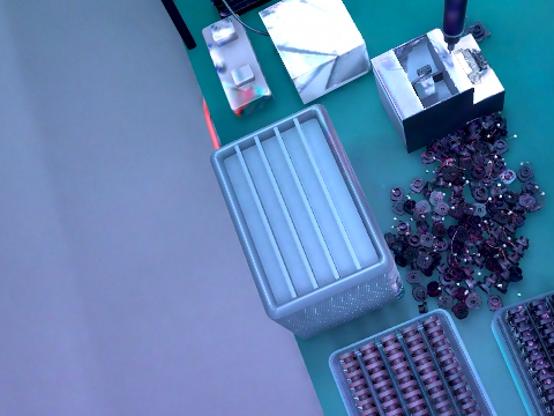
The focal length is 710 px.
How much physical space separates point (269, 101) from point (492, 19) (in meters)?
0.438

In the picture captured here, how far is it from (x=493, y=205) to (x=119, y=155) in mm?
1424

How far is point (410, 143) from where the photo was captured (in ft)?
3.966

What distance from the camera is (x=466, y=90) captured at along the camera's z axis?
1105 mm

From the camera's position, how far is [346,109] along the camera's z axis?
1.309m

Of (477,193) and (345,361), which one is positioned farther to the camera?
(477,193)

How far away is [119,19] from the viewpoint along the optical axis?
96.57 inches

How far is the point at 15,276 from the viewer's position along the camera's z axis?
88.21 inches

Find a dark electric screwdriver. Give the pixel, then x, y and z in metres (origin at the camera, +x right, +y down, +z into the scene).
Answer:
(455, 32), at (0.271, -0.266, 1.067)

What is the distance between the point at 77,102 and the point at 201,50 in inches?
42.99

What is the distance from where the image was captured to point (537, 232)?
1156 millimetres

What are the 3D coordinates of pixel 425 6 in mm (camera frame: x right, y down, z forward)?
(281, -382, 1334)

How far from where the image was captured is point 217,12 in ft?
4.742

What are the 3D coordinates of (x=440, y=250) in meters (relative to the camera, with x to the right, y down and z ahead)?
(0.272, 0.070, 1.172)

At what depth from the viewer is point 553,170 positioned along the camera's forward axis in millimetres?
1181

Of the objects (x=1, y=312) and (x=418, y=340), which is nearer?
(x=418, y=340)

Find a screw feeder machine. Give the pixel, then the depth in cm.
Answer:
[458,80], 111.3 cm

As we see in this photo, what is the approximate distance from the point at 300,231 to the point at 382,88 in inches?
12.08

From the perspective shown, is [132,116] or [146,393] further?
[132,116]

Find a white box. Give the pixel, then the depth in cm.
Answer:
[323,57], 123.1 cm
